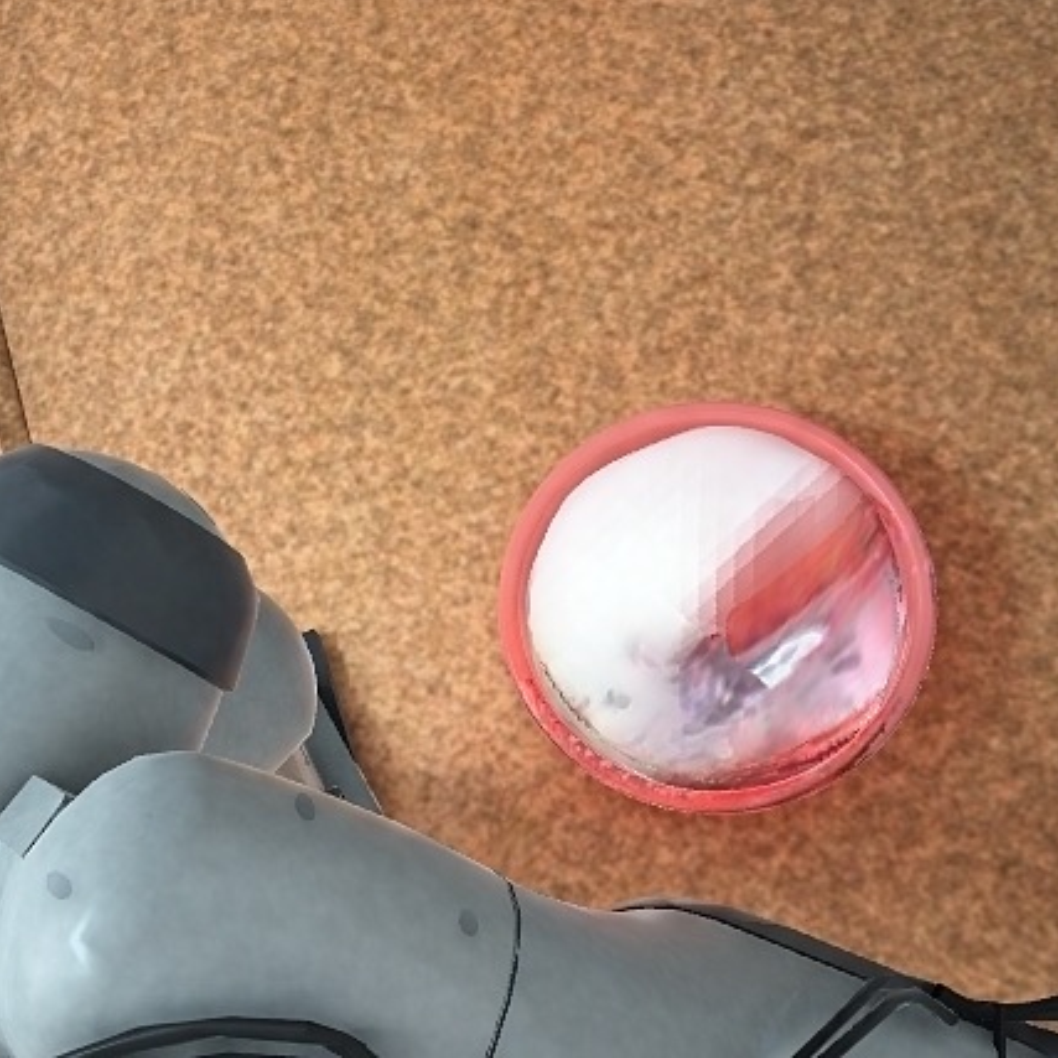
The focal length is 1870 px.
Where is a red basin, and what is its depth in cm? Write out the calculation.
Pixel: (742, 415)
Edge pixels: (498, 608), (936, 608)
Apparent span = 936 − 498 = 438 px
Actual span ≈ 25.4 cm
Depth = focal length × actual span ÷ apparent span = 1870 × 25.4 ÷ 438 = 108.4 cm
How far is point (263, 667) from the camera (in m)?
0.832
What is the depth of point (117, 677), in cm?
51.6
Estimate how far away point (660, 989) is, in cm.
48.4
